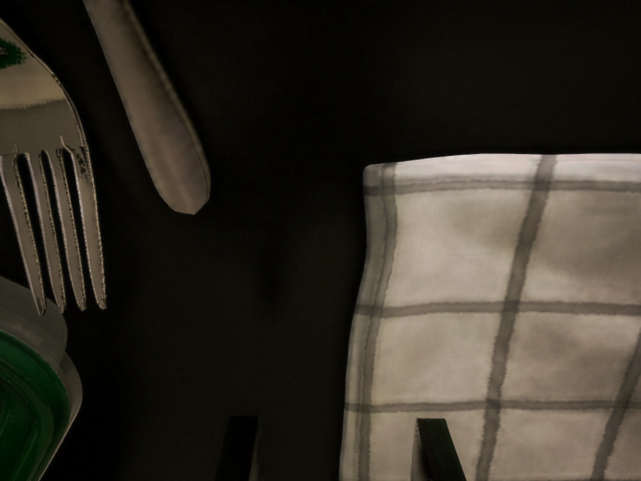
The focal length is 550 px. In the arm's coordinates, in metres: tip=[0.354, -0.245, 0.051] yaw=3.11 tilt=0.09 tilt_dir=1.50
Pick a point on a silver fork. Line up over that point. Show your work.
Silver fork: pixel (49, 126)
Where the gripper would land: (333, 355)
Offset right in the picture ≈ -0.065 m
Offset up in the picture ≈ 0.071 m
Picture right, in the arm's axes = (cos(yaw), sin(yaw)) = (cos(3.11), sin(3.11)) = (-1.000, 0.032)
Picture up, in the arm's axes = (-sin(yaw), cos(yaw)) = (-0.032, -1.000)
Move = offset right × picture right + offset up × picture up = -0.065 × (-1.000, 0.032) + 0.071 × (-0.032, -1.000) = (0.063, -0.073) m
Target = tip + move = (0.354, -0.245) + (0.063, -0.073) = (0.417, -0.318) m
Length of the move = √(0.063² + (-0.073)²) = 0.096 m
Lined up before the move (within 0.02 m)? 0.096 ≥ 0.02, so no
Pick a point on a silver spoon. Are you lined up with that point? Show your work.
Silver spoon: pixel (162, 148)
Where the gripper would land: (333, 355)
Offset right in the picture ≈ -0.040 m
Offset up in the picture ≈ 0.066 m
Picture right, in the arm's axes = (cos(yaw), sin(yaw)) = (cos(3.11), sin(3.11)) = (-1.000, 0.032)
Picture up, in the arm's axes = (-sin(yaw), cos(yaw)) = (-0.032, -1.000)
Move = offset right × picture right + offset up × picture up = -0.040 × (-1.000, 0.032) + 0.066 × (-0.032, -1.000) = (0.038, -0.067) m
Target = tip + move = (0.354, -0.245) + (0.038, -0.067) = (0.392, -0.312) m
Length of the move = √(0.038² + (-0.067)²) = 0.077 m
Lined up (within 0.02 m)? 0.077 ≥ 0.02, so no
